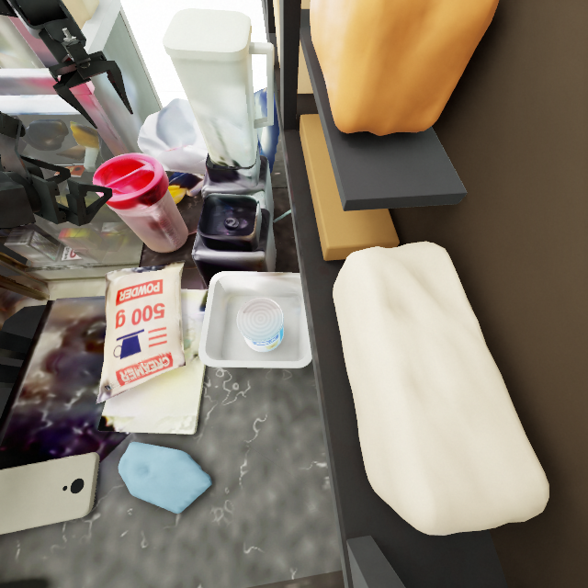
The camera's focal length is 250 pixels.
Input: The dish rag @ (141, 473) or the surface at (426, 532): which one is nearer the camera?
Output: The surface at (426, 532).
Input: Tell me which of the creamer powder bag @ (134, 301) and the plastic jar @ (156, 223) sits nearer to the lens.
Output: The creamer powder bag.
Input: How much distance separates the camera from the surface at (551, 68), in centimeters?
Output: Approx. 12.8 centimetres.
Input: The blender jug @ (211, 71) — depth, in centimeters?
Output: Approx. 42.6 centimetres.
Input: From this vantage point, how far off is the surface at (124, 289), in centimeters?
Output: Approx. 43.0 centimetres.
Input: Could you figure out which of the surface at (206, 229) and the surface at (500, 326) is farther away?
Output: The surface at (206, 229).
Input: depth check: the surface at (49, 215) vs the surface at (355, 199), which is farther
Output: The surface at (49, 215).
